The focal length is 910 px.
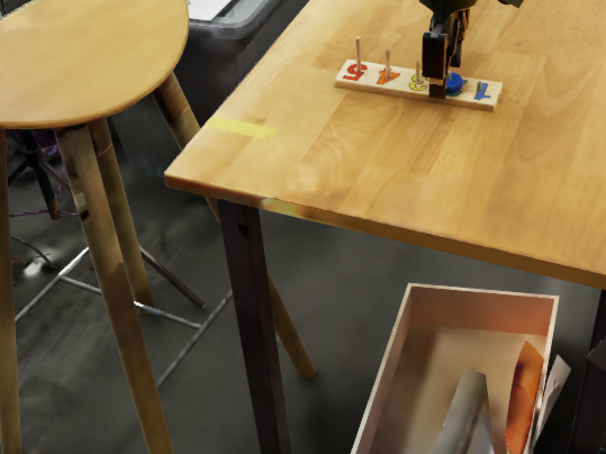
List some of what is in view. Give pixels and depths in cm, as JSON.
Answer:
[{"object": "stool", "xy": [83, 32], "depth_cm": 130.6}]

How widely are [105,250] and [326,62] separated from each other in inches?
15.82

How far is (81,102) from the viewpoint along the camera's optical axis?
1.16m

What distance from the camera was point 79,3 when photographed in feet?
4.45

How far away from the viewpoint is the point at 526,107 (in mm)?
1143

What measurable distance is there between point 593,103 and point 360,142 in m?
0.30

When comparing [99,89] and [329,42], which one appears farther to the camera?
[329,42]

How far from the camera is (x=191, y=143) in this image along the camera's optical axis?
1135 mm

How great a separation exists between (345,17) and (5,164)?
539 mm

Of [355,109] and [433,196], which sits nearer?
[433,196]

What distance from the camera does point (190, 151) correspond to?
112.3 centimetres

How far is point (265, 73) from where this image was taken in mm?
1243

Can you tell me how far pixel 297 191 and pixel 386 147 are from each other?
0.13 metres

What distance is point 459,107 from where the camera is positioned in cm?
115.1

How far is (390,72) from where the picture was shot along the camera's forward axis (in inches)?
46.83

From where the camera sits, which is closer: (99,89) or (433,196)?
(433,196)

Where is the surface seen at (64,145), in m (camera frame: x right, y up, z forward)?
(-0.308, 0.106, 1.184)

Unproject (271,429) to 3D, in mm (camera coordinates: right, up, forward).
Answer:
(-50, -324, 1455)
